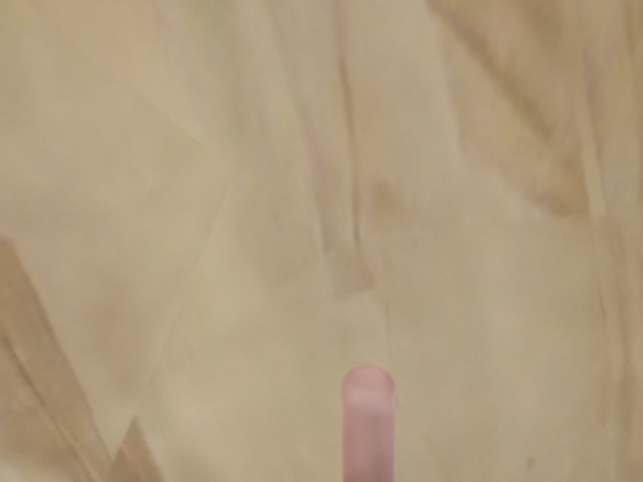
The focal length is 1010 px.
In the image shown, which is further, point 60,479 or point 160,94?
point 60,479

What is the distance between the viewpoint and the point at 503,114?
13.05 inches

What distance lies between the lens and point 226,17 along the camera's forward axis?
29.8 centimetres

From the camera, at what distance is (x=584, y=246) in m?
0.362

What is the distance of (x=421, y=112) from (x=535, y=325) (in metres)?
0.098

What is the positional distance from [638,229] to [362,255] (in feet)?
0.342

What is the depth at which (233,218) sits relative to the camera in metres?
0.326

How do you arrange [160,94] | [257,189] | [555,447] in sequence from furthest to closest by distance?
[555,447]
[257,189]
[160,94]

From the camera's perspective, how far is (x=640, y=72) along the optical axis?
13.22 inches

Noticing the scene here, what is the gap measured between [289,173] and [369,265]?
4.5 cm

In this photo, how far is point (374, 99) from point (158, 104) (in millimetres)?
66

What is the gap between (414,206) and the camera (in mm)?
339

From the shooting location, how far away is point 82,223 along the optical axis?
0.315 meters

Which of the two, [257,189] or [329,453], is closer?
[257,189]

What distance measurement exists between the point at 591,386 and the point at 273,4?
19.6 cm

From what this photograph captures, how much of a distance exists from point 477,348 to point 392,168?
0.082 meters

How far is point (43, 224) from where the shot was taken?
12.32 inches

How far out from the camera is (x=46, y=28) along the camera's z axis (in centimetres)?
28.8

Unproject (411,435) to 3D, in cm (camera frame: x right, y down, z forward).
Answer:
(3.4, 7.4, 38.2)

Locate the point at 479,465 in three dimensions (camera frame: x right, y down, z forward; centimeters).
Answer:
(6.2, 8.9, 39.6)

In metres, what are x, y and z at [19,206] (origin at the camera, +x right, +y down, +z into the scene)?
(-0.090, -0.010, 0.309)

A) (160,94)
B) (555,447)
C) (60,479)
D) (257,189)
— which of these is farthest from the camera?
(555,447)
